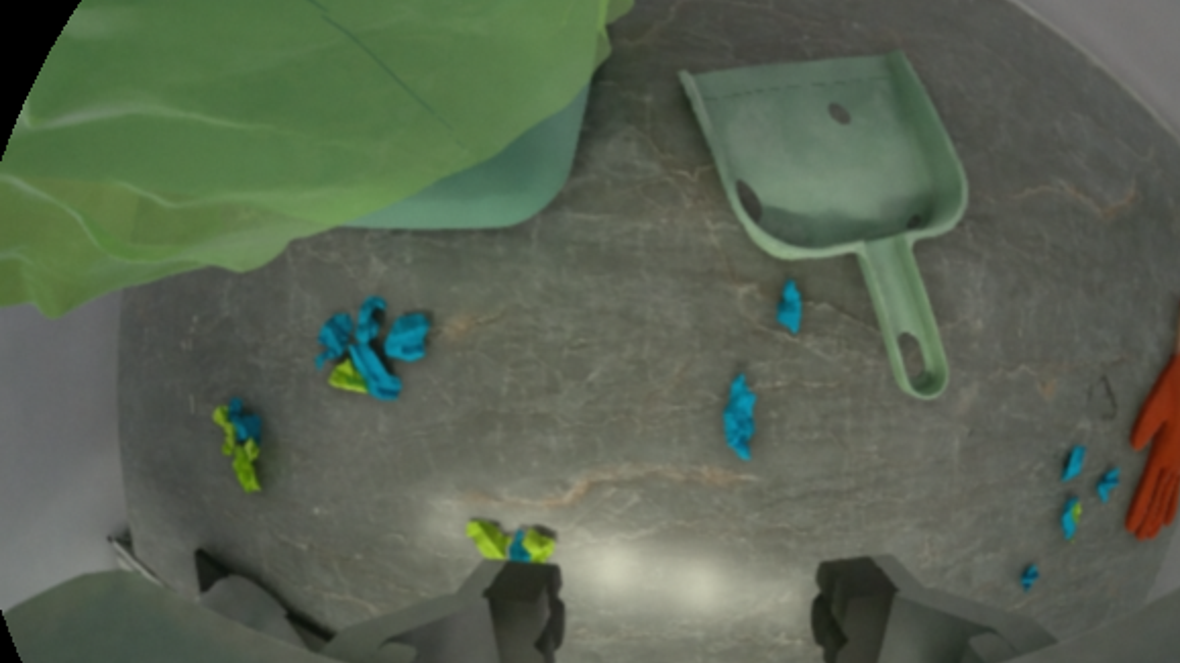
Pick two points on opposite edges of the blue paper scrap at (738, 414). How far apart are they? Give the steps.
Real size ≈ 3.8 cm
Edges: (736, 450), (741, 375)
Apparent size = √((741 - 736)² + (450 - 375)²) = 75 px
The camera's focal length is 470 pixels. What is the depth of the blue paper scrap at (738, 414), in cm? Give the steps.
Depth = focal length × real size / apparent size = 470 × 3.8 / 75 = 23.8 cm
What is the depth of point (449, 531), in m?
0.261
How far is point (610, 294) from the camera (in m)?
0.244
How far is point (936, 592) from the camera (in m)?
0.063
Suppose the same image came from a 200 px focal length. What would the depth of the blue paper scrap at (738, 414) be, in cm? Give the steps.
Depth = focal length × real size / apparent size = 200 × 3.8 / 75 = 10.1 cm
